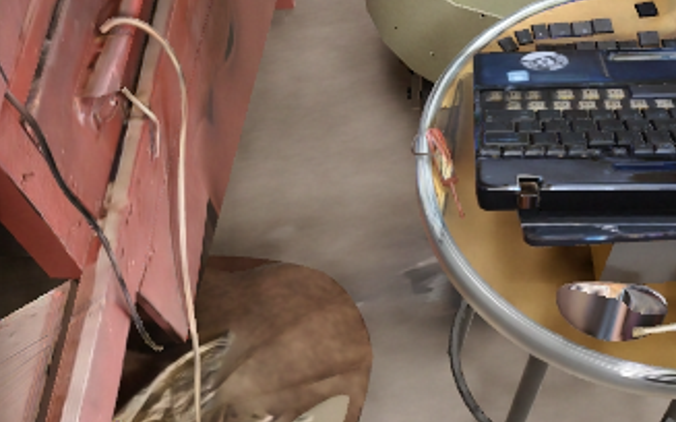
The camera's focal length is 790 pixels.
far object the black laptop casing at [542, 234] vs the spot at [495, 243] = spot at [495, 243]
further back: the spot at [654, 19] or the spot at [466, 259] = spot at [654, 19]
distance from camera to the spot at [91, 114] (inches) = 24.0
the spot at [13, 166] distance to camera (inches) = 19.8
